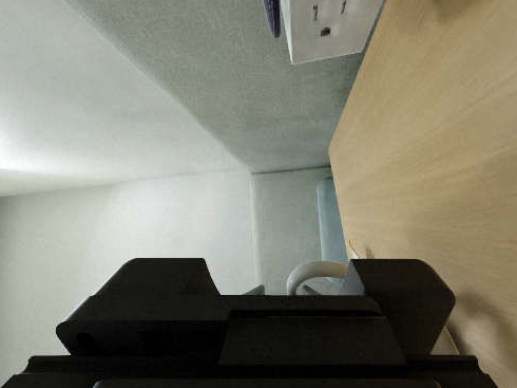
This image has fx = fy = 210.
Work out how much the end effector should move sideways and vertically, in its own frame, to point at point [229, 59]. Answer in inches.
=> left by 3.5 inches, then up by 7.1 inches
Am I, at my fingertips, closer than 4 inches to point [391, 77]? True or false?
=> false
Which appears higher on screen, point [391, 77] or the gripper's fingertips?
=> point [391, 77]
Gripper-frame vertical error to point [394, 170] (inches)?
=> up by 2.7 inches
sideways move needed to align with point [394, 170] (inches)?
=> right by 3.9 inches
